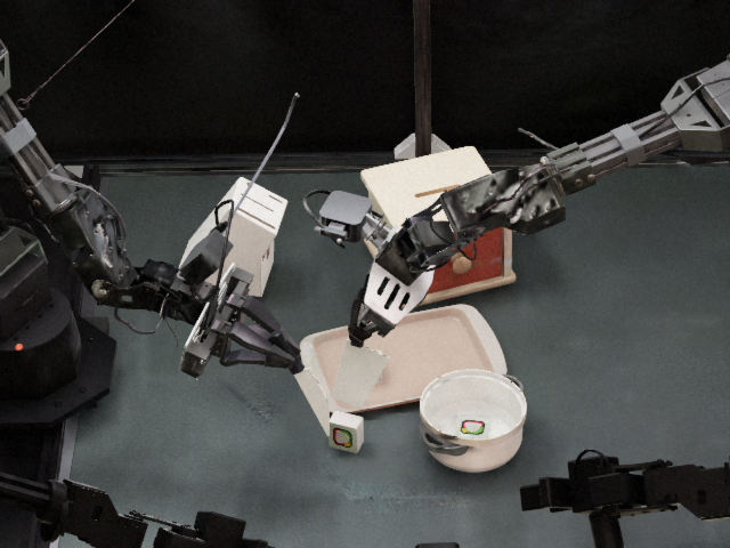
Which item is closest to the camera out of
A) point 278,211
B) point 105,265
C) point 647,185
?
point 105,265

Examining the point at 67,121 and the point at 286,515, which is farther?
the point at 67,121

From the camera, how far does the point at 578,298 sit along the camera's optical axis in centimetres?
280.8

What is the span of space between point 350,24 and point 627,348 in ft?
1.799

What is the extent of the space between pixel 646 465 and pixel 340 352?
2.202 feet

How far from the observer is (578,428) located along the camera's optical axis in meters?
2.627

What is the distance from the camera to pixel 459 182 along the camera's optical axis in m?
2.812

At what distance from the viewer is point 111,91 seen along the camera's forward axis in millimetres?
2969

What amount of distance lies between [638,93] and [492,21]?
221mm

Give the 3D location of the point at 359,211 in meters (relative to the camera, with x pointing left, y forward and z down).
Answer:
(0.005, 2.419, -0.065)

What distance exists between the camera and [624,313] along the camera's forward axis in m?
2.784

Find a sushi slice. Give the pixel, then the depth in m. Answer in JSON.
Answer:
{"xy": [342, 436], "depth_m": 2.593}

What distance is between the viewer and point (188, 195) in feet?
9.804

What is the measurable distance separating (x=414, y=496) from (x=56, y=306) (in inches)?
18.44

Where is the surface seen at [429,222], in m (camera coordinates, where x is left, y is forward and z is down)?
(-0.067, 2.392, -0.054)

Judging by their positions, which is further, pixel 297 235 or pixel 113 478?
pixel 297 235

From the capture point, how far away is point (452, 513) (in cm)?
252.6

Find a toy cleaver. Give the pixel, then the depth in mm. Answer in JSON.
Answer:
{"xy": [362, 371], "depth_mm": 2562}

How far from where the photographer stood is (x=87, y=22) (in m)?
2.903
